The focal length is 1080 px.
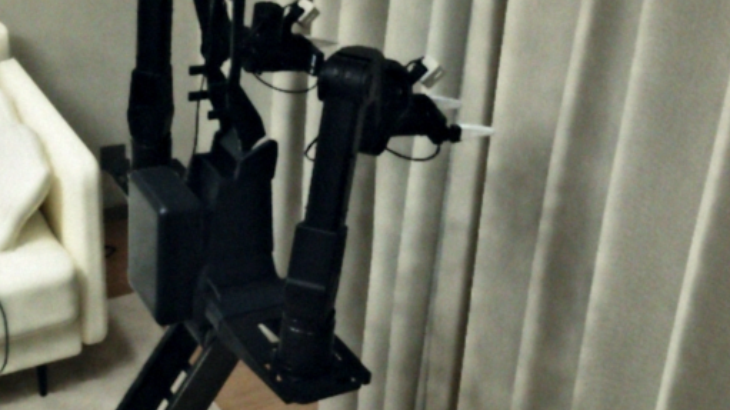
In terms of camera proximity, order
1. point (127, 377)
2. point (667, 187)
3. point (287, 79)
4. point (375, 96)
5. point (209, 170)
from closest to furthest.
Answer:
point (375, 96) → point (667, 187) → point (209, 170) → point (287, 79) → point (127, 377)

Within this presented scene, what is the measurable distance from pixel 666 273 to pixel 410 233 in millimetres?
642

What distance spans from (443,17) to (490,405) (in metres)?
0.83

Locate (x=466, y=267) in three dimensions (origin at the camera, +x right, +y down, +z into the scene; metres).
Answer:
(0.209, 0.129, 2.225)

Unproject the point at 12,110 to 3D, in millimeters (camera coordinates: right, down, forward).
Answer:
(-961, -258, 2988)

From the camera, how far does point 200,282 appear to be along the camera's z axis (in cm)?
178.4

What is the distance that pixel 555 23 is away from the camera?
1866mm

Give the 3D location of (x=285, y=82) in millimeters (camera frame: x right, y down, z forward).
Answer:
(-203, -312, 2747)

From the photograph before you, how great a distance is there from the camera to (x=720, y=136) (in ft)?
4.81

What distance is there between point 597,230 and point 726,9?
0.49 meters

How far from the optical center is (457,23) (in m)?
2.02

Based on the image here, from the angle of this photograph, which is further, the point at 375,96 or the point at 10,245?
the point at 10,245

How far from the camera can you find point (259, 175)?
178.3 centimetres

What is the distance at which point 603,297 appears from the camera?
1767mm

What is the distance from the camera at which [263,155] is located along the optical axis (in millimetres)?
1769

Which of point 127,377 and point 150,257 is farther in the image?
point 127,377

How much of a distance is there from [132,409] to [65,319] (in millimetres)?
871

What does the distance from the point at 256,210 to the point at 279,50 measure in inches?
13.23

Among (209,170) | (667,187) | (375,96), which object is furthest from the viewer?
(209,170)

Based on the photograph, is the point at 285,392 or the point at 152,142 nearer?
the point at 285,392

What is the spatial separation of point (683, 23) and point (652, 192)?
0.28 m

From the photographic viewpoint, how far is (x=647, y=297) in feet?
5.77

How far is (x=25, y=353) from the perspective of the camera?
111.06 inches
